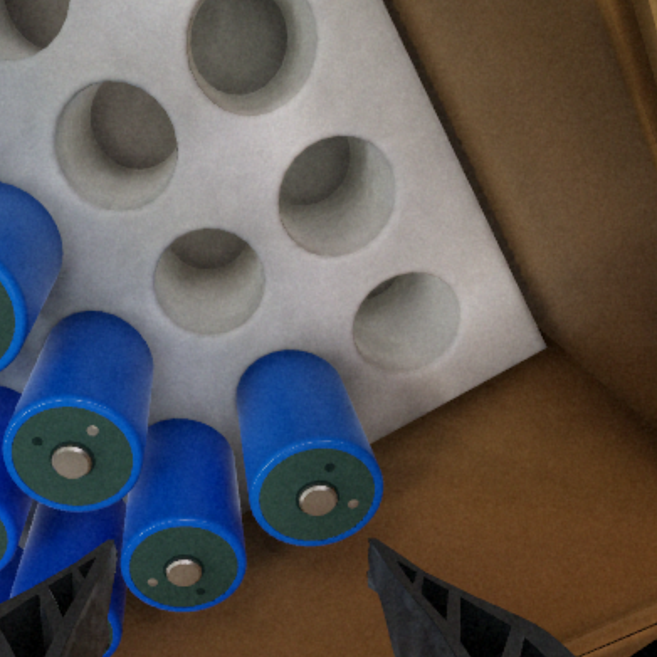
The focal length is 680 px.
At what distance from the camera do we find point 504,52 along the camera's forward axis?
15.5 cm

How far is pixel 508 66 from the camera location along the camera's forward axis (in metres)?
0.157

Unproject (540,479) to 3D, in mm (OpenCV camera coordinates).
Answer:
(60, 46, 209)

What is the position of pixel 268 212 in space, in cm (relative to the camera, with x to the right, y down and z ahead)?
(-2.1, -3.6, 22.1)

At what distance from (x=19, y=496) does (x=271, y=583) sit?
9.2 centimetres

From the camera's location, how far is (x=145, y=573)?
197 mm

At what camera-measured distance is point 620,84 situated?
0.388 ft

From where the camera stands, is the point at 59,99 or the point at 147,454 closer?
the point at 59,99

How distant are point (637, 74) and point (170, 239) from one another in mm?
141

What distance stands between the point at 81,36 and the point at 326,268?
0.100 m

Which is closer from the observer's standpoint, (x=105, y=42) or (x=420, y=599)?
(x=420, y=599)

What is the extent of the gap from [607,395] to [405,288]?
105mm

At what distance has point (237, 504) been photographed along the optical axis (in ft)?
0.721

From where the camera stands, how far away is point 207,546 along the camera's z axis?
19.7cm

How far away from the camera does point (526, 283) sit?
0.252 m

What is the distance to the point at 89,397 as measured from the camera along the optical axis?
17.4cm

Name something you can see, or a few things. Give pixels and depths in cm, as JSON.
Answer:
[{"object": "blue cylindrical battery", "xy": [284, 395], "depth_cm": 21.3}]
